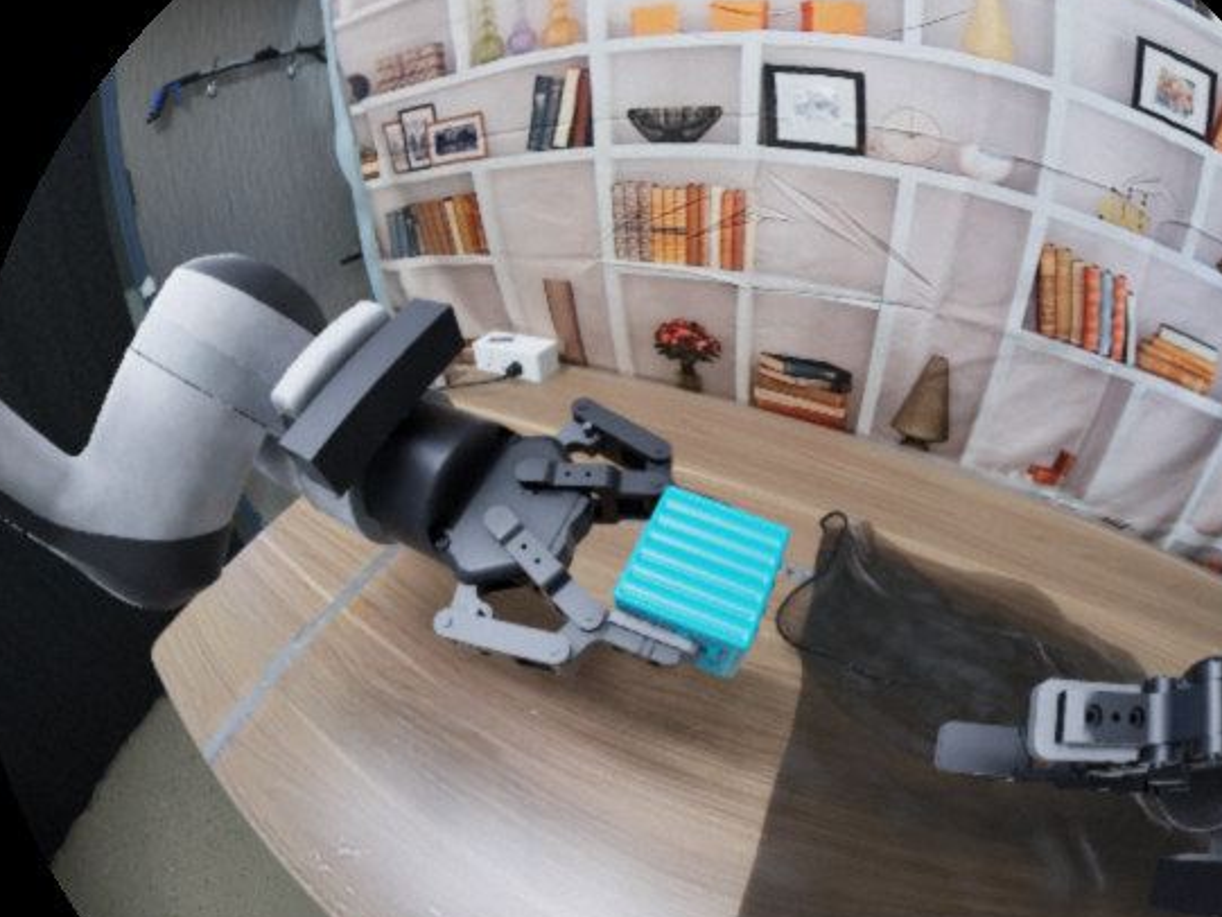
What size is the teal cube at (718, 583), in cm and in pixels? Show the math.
Physical size ≈ 5.4 cm
Edges: (637, 543), (765, 607)
Size in the image = √((765 − 637)² + (607 − 543)²) = 143 px
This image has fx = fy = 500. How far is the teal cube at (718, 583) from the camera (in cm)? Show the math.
Distance = focal length × physical size / size in the image = 500 × 5.4 / 143 = 18.9 cm
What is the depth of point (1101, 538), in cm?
51.6
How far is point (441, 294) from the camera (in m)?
0.748
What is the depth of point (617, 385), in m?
0.731
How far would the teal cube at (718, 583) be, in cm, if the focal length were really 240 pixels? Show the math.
Distance = focal length × physical size / size in the image = 240 × 5.4 / 143 = 9.1 cm
